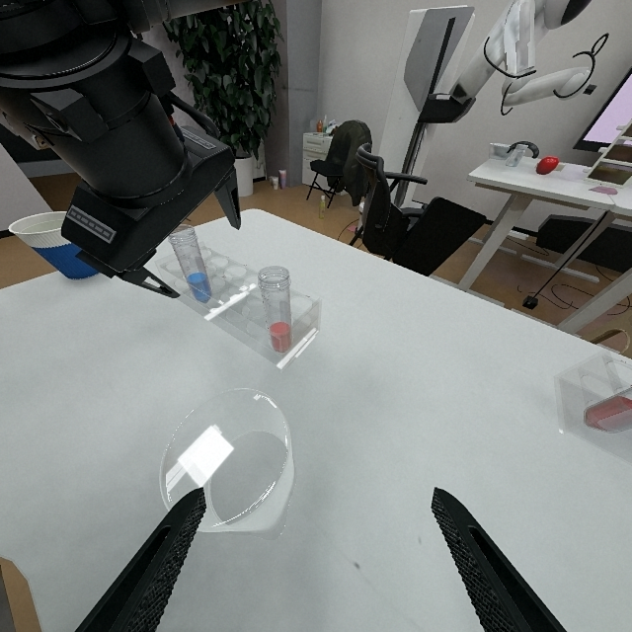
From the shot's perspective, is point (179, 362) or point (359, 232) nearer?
point (179, 362)

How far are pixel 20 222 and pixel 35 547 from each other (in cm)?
41.2

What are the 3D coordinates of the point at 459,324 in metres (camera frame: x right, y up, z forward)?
(0.228, -0.013, 0.344)

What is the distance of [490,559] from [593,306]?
69.46 inches

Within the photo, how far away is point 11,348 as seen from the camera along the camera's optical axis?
0.266 metres

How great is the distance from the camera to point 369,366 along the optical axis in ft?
0.916

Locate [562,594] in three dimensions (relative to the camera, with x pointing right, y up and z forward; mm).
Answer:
(178, -201, 156)

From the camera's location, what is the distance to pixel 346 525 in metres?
0.174

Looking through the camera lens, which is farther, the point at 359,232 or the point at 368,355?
the point at 359,232

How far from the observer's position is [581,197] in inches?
37.20

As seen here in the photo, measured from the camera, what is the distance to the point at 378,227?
871 mm

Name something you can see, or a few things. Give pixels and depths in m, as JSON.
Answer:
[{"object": "black chair", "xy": [426, 243], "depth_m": 0.871}, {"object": "test tube", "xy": [186, 254], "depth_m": 0.258}, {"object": "clear glass beaker", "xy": [242, 478], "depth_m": 0.111}]

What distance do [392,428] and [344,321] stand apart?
15.6cm

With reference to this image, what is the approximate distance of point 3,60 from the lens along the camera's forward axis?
7.7 cm

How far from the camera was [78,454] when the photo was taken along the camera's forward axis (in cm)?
19.6

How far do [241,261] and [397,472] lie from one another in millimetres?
410

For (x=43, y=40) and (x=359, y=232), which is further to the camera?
(x=359, y=232)

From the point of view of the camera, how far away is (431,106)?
4.325 feet
